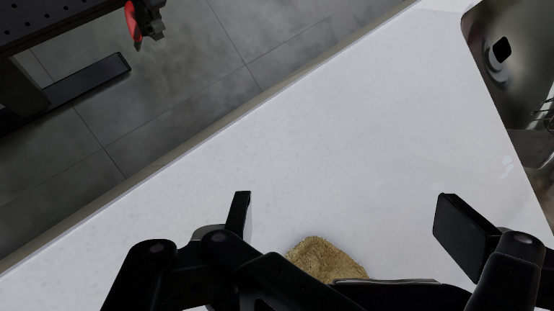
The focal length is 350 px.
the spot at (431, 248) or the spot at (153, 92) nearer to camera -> The spot at (431, 248)
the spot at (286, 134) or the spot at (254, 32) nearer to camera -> The spot at (286, 134)
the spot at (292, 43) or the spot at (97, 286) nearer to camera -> The spot at (97, 286)
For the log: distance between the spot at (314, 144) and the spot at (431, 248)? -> 27 cm
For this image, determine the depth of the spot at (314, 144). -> 47 cm
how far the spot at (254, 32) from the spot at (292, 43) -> 17 cm
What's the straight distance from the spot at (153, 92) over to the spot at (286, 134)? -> 89 cm
